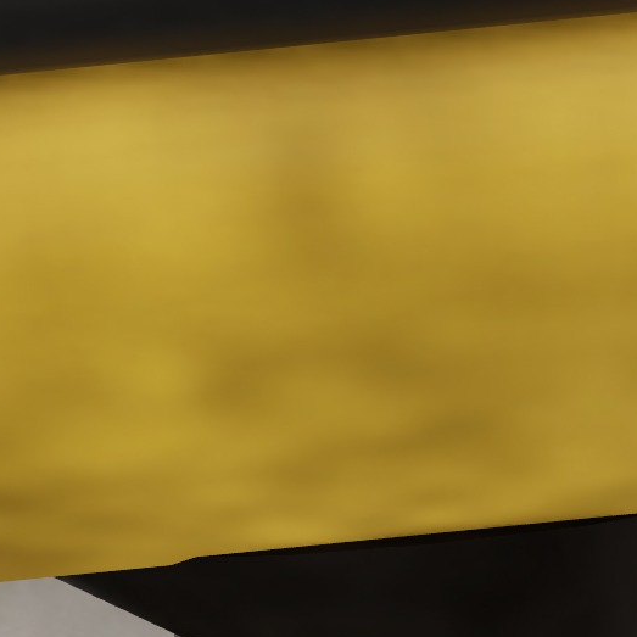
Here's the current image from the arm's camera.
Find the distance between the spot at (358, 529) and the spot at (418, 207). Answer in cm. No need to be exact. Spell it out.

Two centimetres

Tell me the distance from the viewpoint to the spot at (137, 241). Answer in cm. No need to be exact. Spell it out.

Three centimetres

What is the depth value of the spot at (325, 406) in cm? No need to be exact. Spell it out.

Four centimetres

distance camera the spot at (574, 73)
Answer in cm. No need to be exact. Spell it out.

Three centimetres

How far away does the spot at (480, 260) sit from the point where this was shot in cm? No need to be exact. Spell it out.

Three centimetres

